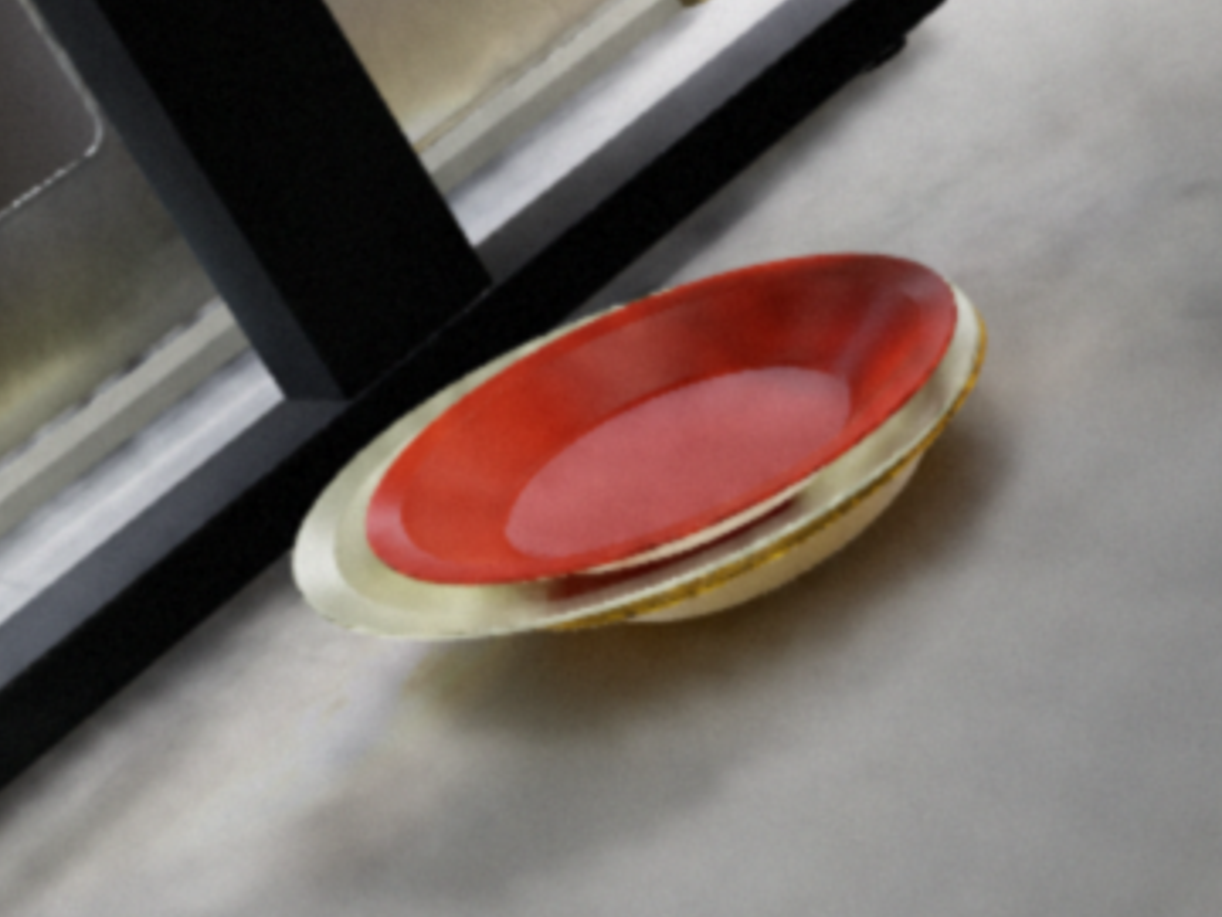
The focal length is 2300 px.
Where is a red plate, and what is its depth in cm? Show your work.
Pixel: (680, 460)
Edges: (371, 549), (956, 299)
Size in the image = sqrt((956 - 371)**2 + (549 - 299)**2) = 636 px
Actual size ~ 17.8 cm
Distance = focal length * actual size / size in the image = 2300 * 17.8 / 636 = 64.4 cm
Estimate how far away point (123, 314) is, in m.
1.114
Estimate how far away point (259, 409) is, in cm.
104.8
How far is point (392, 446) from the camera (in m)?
0.728
